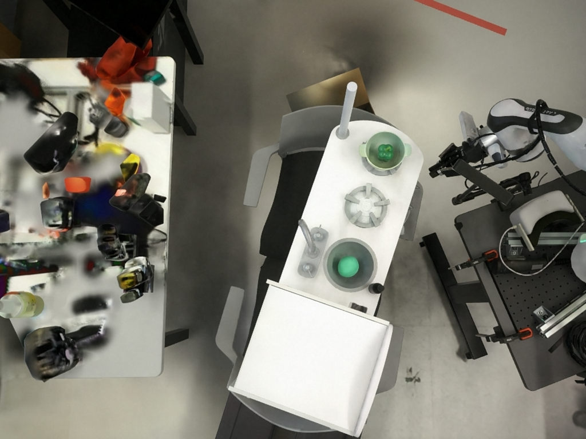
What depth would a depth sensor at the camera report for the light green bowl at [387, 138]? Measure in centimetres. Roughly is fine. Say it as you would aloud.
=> One hundred fifty-one centimetres.
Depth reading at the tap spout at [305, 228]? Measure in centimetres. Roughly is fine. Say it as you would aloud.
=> One hundred thirty-five centimetres.
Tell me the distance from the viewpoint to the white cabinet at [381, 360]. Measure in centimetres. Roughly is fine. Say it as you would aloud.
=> One hundred four centimetres.
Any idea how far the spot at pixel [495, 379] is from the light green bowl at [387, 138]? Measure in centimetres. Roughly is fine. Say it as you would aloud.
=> One hundred forty-two centimetres.
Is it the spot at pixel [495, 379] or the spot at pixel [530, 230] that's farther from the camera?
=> The spot at pixel [495, 379].
